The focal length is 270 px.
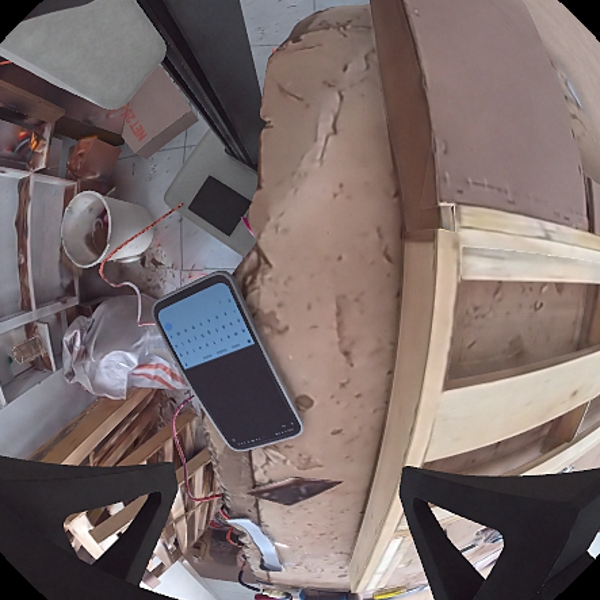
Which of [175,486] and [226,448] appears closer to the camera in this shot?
[175,486]

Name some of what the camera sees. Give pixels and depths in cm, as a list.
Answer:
- smartphone [226,339]: 21.7 cm

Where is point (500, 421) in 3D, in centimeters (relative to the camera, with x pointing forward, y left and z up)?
(18.9, -18.9, -11.5)

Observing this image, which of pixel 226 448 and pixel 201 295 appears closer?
pixel 201 295

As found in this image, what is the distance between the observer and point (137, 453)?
88.5 centimetres

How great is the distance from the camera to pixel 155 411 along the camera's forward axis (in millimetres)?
1263

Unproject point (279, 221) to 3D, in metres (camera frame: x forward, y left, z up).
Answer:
(0.211, 0.016, 0.063)

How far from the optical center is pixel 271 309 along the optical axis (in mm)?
224

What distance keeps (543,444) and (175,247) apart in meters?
1.38

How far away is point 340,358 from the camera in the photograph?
235mm

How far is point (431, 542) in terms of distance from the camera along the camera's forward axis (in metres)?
0.06

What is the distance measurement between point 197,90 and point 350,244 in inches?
16.06

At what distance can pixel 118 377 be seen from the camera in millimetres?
906

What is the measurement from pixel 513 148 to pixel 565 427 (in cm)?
41.0

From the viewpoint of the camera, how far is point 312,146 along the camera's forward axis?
0.657 ft

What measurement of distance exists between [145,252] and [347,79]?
121.9 cm

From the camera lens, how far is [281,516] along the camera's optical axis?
28.7 centimetres

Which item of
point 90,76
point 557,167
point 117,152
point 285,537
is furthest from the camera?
point 117,152
